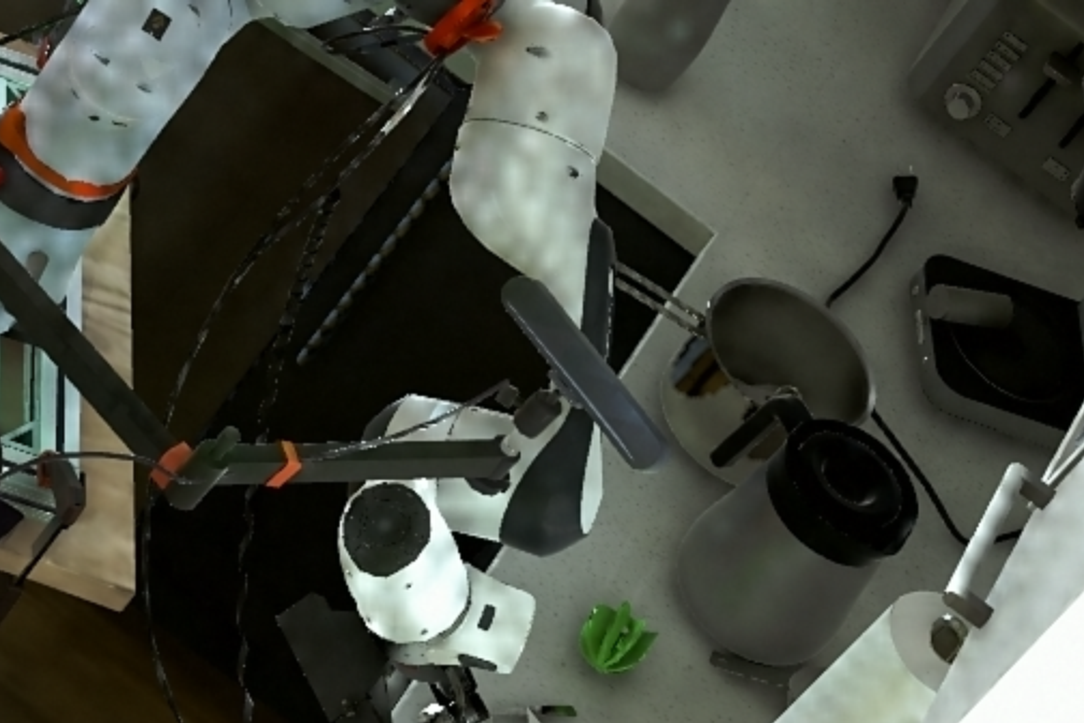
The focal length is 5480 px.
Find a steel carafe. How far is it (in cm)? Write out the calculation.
Location: (747, 582)
Opposite edges: (707, 630), (860, 428)
Span in pixels = √((860 - 707)² + (630 - 428)²) = 253 px
True span ≈ 21.6 cm
Depth = focal length · true span / span in pixels = 5480 · 21.6 / 253 = 467.9 cm
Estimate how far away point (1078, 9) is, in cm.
515.3
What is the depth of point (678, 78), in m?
5.091
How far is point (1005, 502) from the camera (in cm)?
410.5
